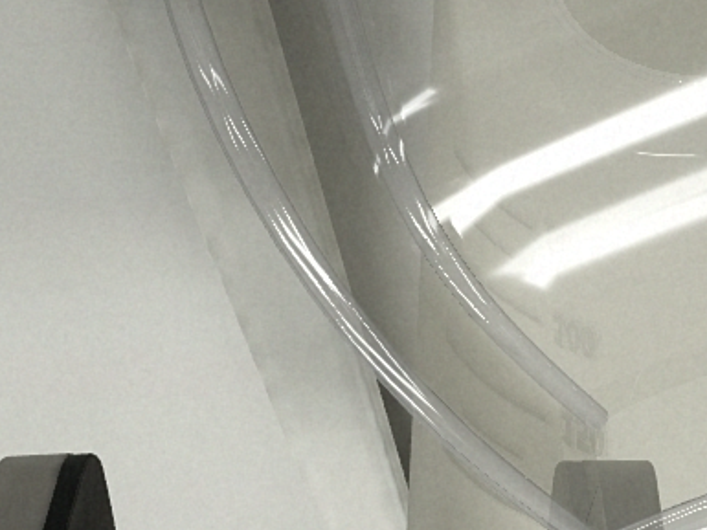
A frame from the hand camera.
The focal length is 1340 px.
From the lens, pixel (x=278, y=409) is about 6.4 in away.
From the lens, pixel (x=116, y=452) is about 8.6 in away.
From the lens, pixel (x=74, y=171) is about 6.5 in away.
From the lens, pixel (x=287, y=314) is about 5.7 in away.
